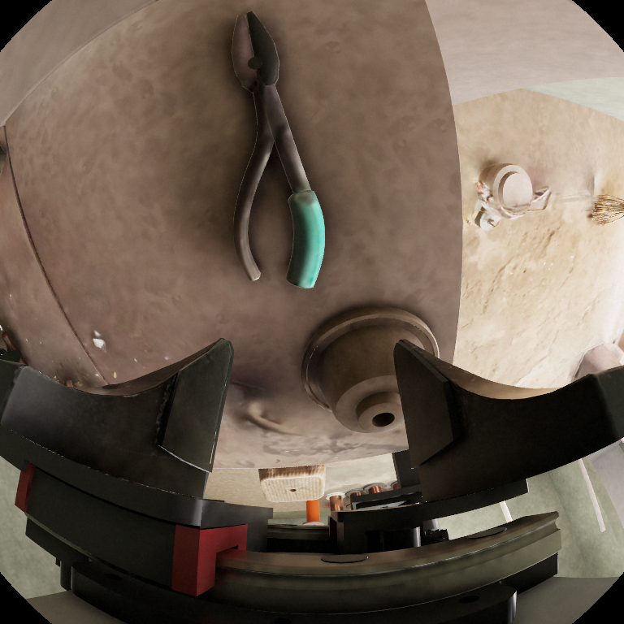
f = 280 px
**Question:** How far is the pliers at (302, 194) from where the picture was taken? Reply in plain English.
**Answer:** Looks like 5.6 in.

**Question:** How far does the camera sit from the point at (335, 407)? Reply in plain English.
**Answer:** I'd say 7.2 in.

**Question:** how far apart the point at (297, 372) and the pliers at (302, 194)
Reply in plain English.
**Answer:** approx 5.5 in

**Question:** Report the point-to-point distance between the point at (316, 232) and the point at (390, 351). Reply in plain English.
**Answer:** They're about 3.6 in apart.

**Question:** How much distance separates the camera from the point at (359, 243)? Reply in plain English.
**Answer:** 6.7 in or so.

**Question:** What depth does the camera see the point at (146, 335) at? Reply in plain English.
**Answer:** It's 8.2 in away.

